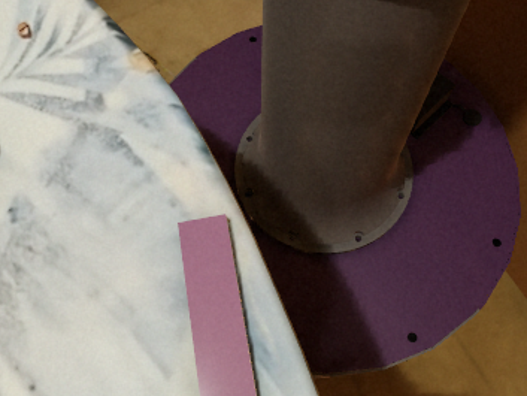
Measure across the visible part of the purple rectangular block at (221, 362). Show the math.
Actual size ~ 2.0 cm
Endpoints: (195, 367), (250, 358)
Size in the image = sqrt((250 - 195)**2 + (367 - 358)**2) = 56 px
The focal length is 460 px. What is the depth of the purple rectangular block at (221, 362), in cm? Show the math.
Depth = focal length * actual size / size in the image = 460 * 2.0 / 56 = 16.4 cm
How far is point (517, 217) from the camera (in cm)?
64.3
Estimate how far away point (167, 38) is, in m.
1.14
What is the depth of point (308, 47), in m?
0.33
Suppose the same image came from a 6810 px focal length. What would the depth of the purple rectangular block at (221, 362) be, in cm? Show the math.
Depth = focal length * actual size / size in the image = 6810 * 2.0 / 56 = 243.2 cm
